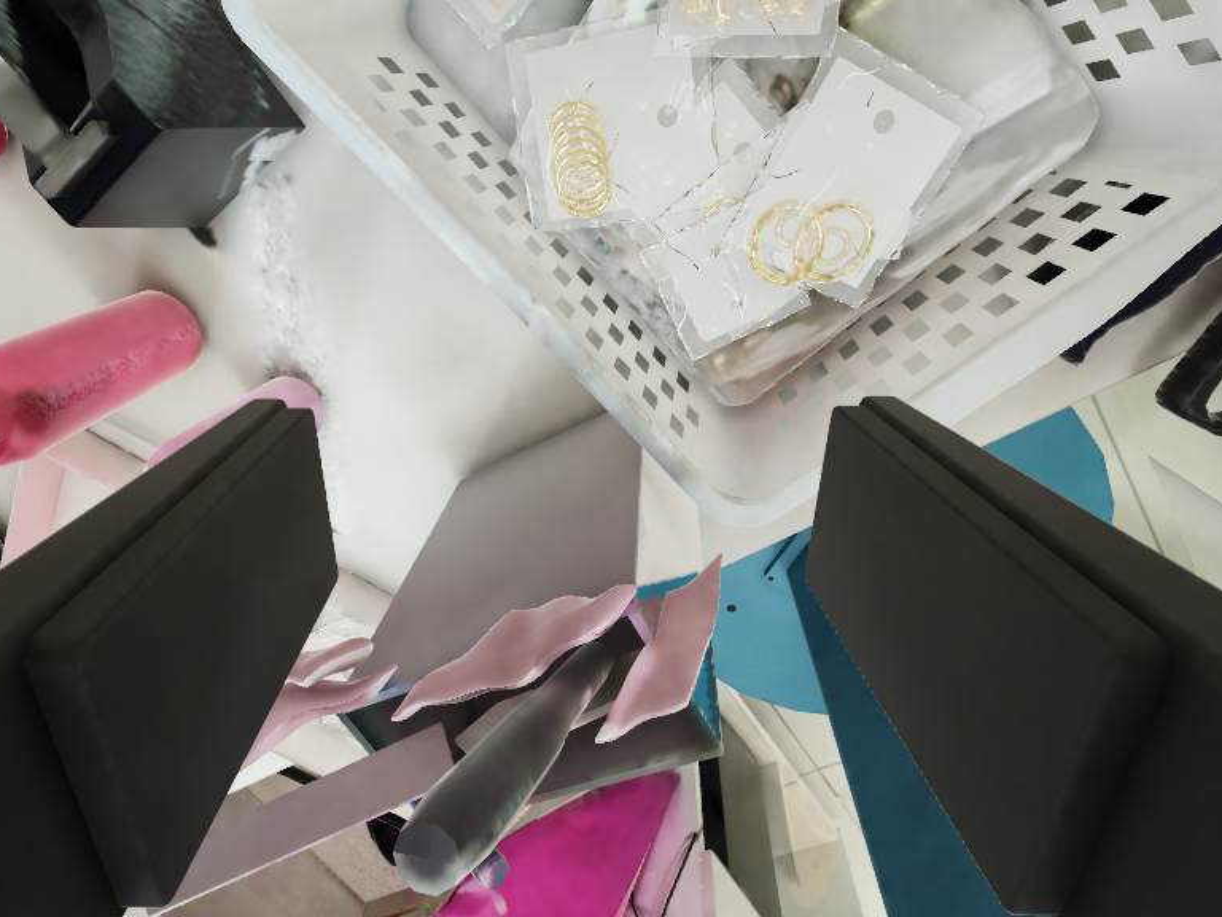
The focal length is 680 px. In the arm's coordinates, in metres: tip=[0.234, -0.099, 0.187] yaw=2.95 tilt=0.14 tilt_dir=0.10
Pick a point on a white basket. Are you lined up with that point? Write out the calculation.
White basket: pixel (1184, 121)
Spot straight below the gripper: (629, 244)
Gap right in the image ≈ 0.156 m
Gap up in the image ≈ 0.038 m
Image right, in the arm's axes = (cos(yaw), sin(yaw)) = (cos(2.95), sin(2.95)) = (-0.982, 0.190)
Image up, in the arm's axes = (-sin(yaw), cos(yaw)) = (-0.190, -0.982)
Move = gap right × image right + gap up × image up = 0.156 × (-0.982, 0.190) + 0.038 × (-0.190, -0.982) = (-0.160, -0.008) m
Goal = tip + move = (0.234, -0.099) + (-0.160, -0.008) = (0.074, -0.107) m
Length of the move = √((-0.160)² + (-0.008)²) = 0.160 m
Lined up (within 0.02 m)? 0.160 ≥ 0.02, so no
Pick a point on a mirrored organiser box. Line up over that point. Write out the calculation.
Mirrored organiser box: pixel (533, 667)
Spot straight below the gripper: (629, 244)
Gap right in the image ≈ -0.015 m
Gap up in the image ≈ -0.079 m
Image right, in the arm's axes = (cos(yaw), sin(yaw)) = (cos(2.95), sin(2.95)) = (-0.982, 0.190)
Image up, in the arm's axes = (-sin(yaw), cos(yaw)) = (-0.190, -0.982)
Move = gap right × image right + gap up × image up = -0.015 × (-0.982, 0.190) + (-0.079) × (-0.190, -0.982) = (0.030, 0.075) m
Goal = tip + move = (0.234, -0.099) + (0.030, 0.075) = (0.264, -0.024) m
Length of the move = √(0.030² + 0.075²) = 0.081 m
Lined up to begin with (within 0.02 m)? 0.081 ≥ 0.02, so no
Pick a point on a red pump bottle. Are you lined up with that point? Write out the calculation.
Red pump bottle: pixel (21, 397)
Spot straight below the gripper: (629, 244)
Gap right in the image ≈ -0.199 m
Gap up in the image ≈ -0.041 m
Image right, in the arm's axes = (cos(yaw), sin(yaw)) = (cos(2.95), sin(2.95)) = (-0.982, 0.190)
Image up, in the arm's axes = (-sin(yaw), cos(yaw)) = (-0.190, -0.982)
Move = gap right × image right + gap up × image up = -0.199 × (-0.982, 0.190) + (-0.041) × (-0.190, -0.982) = (0.203, 0.002) m
Goal = tip + move = (0.234, -0.099) + (0.203, 0.002) = (0.437, -0.097) m
Length of the move = √(0.203² + 0.002²) = 0.203 m
Lined up (within 0.02 m)? 0.203 ≥ 0.02, so no
